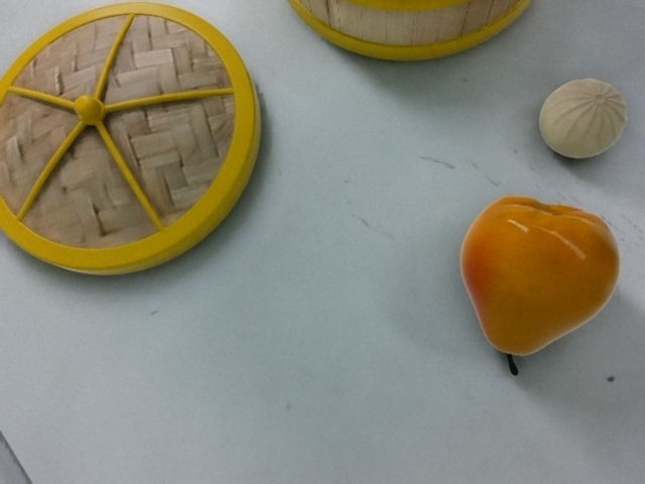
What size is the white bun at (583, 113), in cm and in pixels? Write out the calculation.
Real size ≈ 4.9 cm
Edge pixels: (583, 79), (583, 158)
Size in pixels = 158 − 79 = 79 px
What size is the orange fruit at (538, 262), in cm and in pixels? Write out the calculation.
Real size ≈ 8.2 cm
Edge pixels: (475, 310), (599, 217)
Size in pixels = √((599 − 475)² + (310 − 217)²) = 155 px
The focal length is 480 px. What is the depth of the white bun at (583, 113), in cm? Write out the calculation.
Depth = focal length × real size ÷ size in pixels = 480 × 4.9 ÷ 79 = 29.8 cm
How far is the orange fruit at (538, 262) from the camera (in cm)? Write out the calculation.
Depth = focal length × real size ÷ size in pixels = 480 × 8.2 ÷ 155 = 25.4 cm
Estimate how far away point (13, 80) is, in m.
0.371
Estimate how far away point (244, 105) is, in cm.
34.3
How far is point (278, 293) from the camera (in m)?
0.325
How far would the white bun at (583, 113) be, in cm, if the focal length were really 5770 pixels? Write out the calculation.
Depth = focal length × real size ÷ size in pixels = 5770 × 4.9 ÷ 79 = 357.9 cm
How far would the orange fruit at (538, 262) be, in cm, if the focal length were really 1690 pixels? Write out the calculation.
Depth = focal length × real size ÷ size in pixels = 1690 × 8.2 ÷ 155 = 89.4 cm
